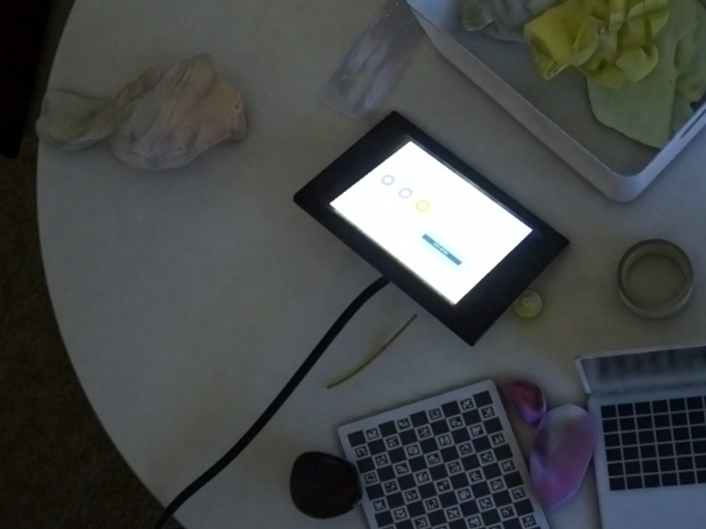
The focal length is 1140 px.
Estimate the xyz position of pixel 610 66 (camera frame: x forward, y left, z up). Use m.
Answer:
(1.418, -0.323, 0.248)

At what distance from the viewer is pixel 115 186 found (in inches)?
64.63

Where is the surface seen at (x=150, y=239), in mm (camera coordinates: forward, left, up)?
(1610, 283, 35)

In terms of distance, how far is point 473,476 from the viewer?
141.8cm

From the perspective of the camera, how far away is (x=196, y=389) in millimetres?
1545

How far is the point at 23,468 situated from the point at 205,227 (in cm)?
103.6

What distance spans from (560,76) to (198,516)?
75.6cm

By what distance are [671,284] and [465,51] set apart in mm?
389

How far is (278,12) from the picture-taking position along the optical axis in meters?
1.634

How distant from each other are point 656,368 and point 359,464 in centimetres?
40.8

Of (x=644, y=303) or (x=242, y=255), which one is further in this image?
(x=242, y=255)

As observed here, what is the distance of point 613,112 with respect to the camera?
146.6 cm

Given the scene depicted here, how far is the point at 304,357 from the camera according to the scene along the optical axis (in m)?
1.515

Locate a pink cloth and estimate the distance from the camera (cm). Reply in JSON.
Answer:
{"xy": [157, 135], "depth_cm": 155.5}

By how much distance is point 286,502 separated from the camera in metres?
1.480

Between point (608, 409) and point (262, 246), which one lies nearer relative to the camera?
point (608, 409)

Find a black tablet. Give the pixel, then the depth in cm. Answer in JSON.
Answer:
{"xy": [427, 211], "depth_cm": 145.5}

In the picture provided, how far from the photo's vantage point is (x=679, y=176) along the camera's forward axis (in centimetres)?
143.7

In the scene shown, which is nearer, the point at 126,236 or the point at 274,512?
the point at 274,512
